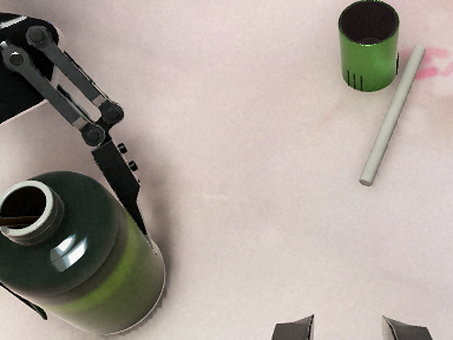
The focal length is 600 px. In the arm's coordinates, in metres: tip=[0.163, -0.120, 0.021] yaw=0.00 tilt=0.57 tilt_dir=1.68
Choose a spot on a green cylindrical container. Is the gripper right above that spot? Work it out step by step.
Green cylindrical container: pixel (373, 32)
Going straight down, the gripper lands: below the picture
Offset right in the picture ≈ 0.014 m
Offset up in the picture ≈ 0.196 m
Picture right, in the arm's axes = (cos(yaw), sin(yaw)) = (cos(0.00), sin(0.00)) = (1.000, 0.000)
Picture up, in the arm's axes = (-sin(yaw), cos(yaw)) = (0.000, 1.000)
Move = offset right × picture right + offset up × picture up = 0.014 × (1.000, 0.000) + 0.196 × (0.000, 1.000) = (0.014, 0.196) m
New position = tip + move = (0.163, -0.120) + (0.014, 0.196) = (0.177, 0.076) m
Length of the move = √(0.014² + 0.196²) = 0.196 m
Lined up (within 0.02 m)? 0.196 ≥ 0.02, so no
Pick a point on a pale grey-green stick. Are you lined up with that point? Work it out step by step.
Pale grey-green stick: pixel (387, 131)
Going straight down, the gripper lands: below the picture
Offset right in the picture ≈ 0.021 m
Offset up in the picture ≈ 0.131 m
Picture right, in the arm's axes = (cos(yaw), sin(yaw)) = (cos(0.00), sin(0.00)) = (1.000, 0.000)
Picture up, in the arm's axes = (-sin(yaw), cos(yaw)) = (0.000, 1.000)
Move = offset right × picture right + offset up × picture up = 0.021 × (1.000, 0.000) + 0.131 × (0.000, 1.000) = (0.021, 0.131) m
New position = tip + move = (0.163, -0.120) + (0.021, 0.131) = (0.184, 0.011) m
Length of the move = √(0.021² + 0.131²) = 0.133 m
Lined up (within 0.02 m)? 0.133 ≥ 0.02, so no
